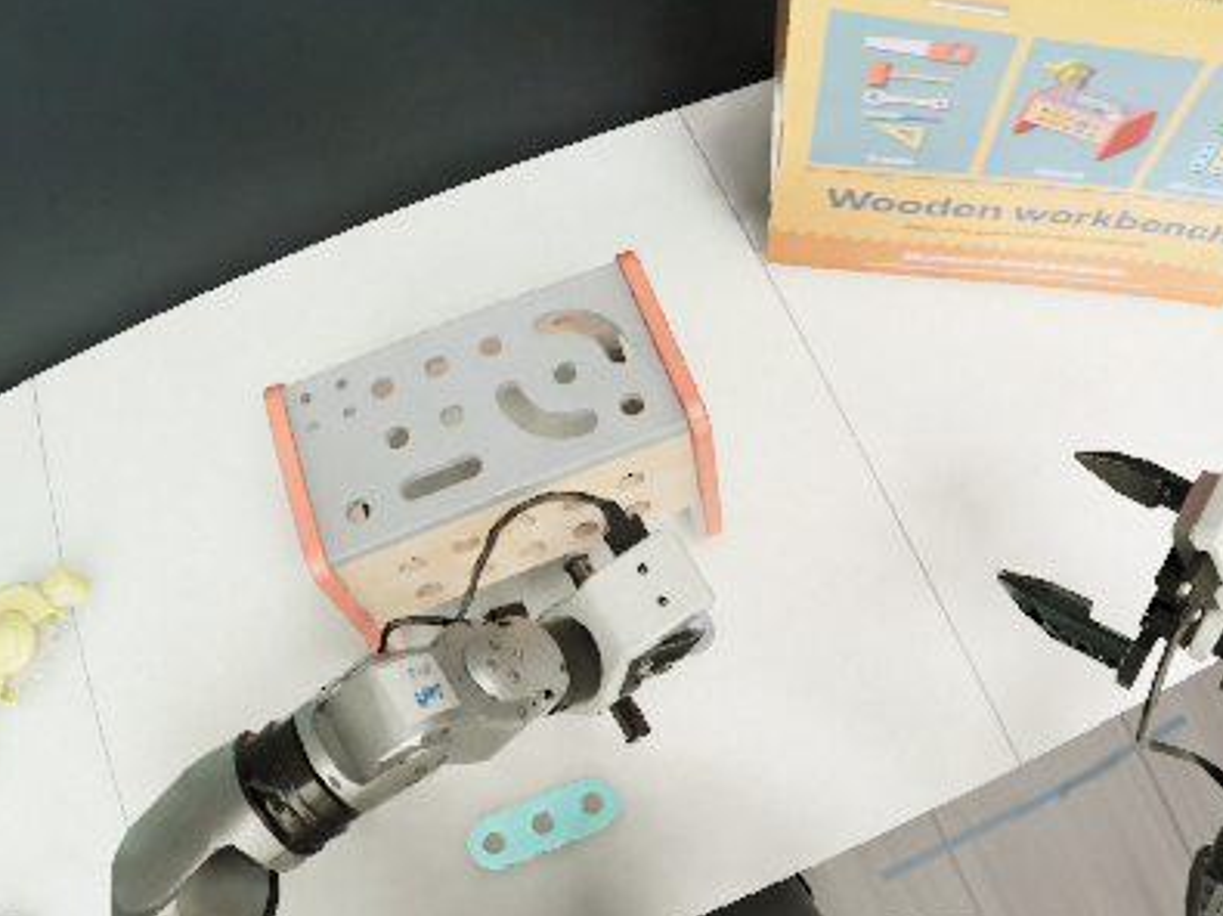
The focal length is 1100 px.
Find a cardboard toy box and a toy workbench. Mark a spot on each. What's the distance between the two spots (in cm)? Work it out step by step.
Cardboard toy box: pixel (1202, 72), depth ≈ 58.3 cm
Toy workbench: pixel (351, 403), depth ≈ 61.5 cm
Offset across the image ≈ 54.7 cm
Depth offset = 61.5 - 58.3 = 3.2 cm
Total distance = √(offset across the image² + depth offset²) = √(54.7² + 3.2²) = 54.8 cm
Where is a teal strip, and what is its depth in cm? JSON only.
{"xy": [527, 837], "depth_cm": 68.7}
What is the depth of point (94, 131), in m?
0.628
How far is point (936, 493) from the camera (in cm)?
78.4
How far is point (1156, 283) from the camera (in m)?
0.827
